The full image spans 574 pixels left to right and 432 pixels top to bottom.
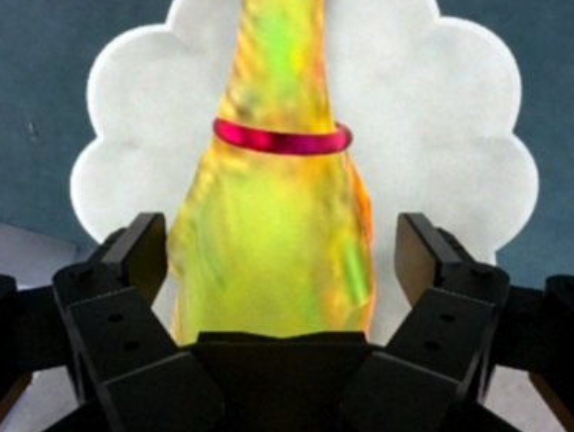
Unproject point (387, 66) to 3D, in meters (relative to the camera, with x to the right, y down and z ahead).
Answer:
(0.037, -0.056, 0.173)

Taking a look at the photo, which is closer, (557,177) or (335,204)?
(335,204)

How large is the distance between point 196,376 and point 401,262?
95 millimetres

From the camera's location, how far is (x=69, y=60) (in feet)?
1.083

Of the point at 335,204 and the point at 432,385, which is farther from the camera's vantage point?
the point at 335,204

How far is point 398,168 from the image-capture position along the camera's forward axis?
193 millimetres

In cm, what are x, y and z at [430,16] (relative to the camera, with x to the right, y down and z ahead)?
(4.8, -6.6, 15.3)

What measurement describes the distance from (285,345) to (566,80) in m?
0.347

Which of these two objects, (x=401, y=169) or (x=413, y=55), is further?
(x=401, y=169)

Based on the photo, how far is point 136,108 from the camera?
17.3cm

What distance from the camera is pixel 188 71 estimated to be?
0.171 m

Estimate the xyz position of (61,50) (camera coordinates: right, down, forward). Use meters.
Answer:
(-0.161, -0.118, 0.328)

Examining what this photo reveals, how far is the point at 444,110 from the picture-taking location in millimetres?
178

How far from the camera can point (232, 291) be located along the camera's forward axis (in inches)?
4.96

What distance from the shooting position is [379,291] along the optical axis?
208 mm

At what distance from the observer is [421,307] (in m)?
0.085

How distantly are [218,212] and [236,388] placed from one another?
0.224 feet

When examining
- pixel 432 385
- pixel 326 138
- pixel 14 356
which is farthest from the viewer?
pixel 326 138

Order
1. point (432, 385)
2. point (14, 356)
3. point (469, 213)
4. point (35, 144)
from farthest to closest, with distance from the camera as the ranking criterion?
point (35, 144) → point (469, 213) → point (14, 356) → point (432, 385)

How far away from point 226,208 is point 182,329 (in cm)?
3.9

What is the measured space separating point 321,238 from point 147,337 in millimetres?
61

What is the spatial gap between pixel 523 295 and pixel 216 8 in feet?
0.420

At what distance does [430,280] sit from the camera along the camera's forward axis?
0.118 metres
